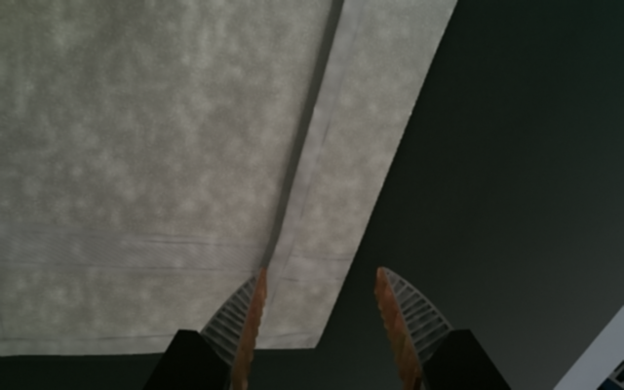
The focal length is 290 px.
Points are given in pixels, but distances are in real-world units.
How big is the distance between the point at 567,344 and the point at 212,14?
588 mm

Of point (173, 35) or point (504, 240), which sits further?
point (504, 240)

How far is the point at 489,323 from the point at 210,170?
0.341m

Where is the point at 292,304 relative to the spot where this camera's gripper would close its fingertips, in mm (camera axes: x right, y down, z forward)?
(-17, 32, 66)

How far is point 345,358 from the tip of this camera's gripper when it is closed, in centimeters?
17.7

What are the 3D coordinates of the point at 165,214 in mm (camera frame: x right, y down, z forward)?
(-77, 10, 153)

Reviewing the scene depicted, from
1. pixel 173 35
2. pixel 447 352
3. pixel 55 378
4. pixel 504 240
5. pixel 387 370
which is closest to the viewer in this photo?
pixel 447 352

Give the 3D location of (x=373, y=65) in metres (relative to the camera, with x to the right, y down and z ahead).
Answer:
(0.031, -0.065, 0.147)

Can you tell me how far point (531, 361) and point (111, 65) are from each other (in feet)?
1.841

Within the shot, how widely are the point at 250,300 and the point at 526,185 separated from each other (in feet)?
0.805

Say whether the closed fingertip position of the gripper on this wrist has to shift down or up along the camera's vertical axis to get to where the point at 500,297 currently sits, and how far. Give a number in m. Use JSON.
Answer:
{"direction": "down", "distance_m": 0.067}

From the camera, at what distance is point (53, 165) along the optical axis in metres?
0.127

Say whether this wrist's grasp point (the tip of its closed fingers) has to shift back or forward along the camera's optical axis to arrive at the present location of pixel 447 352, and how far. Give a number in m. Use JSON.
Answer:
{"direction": "back", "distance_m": 0.043}

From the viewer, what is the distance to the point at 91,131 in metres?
0.127

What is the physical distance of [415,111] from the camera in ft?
0.589

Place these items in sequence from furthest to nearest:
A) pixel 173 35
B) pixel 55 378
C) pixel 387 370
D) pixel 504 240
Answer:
pixel 387 370, pixel 504 240, pixel 55 378, pixel 173 35

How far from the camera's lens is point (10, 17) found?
104mm

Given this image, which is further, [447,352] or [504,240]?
[504,240]

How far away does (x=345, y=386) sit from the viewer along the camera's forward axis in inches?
11.31

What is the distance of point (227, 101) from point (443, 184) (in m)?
0.159

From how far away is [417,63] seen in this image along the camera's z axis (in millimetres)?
158

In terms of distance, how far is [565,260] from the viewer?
31.5cm

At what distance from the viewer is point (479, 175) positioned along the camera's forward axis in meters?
0.220

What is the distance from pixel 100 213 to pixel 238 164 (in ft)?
0.231

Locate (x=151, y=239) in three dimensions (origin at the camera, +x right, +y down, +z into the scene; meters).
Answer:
(-0.087, 0.024, 0.158)

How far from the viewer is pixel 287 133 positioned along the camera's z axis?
15.4 cm

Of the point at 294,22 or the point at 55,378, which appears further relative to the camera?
the point at 55,378
